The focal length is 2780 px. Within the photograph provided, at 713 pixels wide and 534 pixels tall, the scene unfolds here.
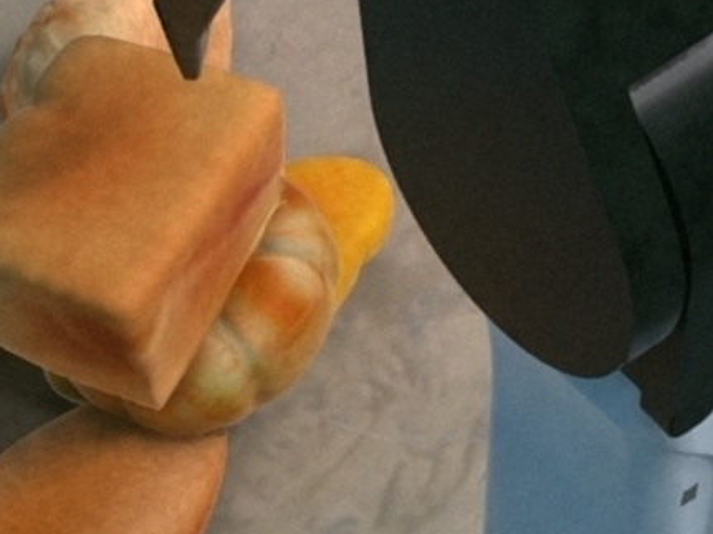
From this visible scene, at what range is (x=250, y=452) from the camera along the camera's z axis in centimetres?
86.6

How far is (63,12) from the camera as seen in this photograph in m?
0.862

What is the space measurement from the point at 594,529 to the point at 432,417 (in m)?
0.364

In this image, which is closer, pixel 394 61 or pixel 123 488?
pixel 394 61

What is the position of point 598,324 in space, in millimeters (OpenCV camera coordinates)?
(36, 9, 414)

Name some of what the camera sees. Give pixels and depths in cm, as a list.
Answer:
- square bread loaf (50, 225): 76.3 cm
- round ribbed bread (282, 290): 80.7 cm

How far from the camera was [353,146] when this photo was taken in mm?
940

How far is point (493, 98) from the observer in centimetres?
40.3

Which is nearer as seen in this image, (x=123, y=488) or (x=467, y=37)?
(x=467, y=37)

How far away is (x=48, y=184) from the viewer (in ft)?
2.533

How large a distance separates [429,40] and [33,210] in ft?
1.214

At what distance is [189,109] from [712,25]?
15.65 inches

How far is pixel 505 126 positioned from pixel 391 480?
46.3 centimetres

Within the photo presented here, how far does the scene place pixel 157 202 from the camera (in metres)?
0.764

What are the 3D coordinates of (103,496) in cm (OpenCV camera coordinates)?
(-7.4, 6.7, 80.7)

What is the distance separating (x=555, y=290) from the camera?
1.380 feet

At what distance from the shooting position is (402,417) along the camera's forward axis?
0.873 metres
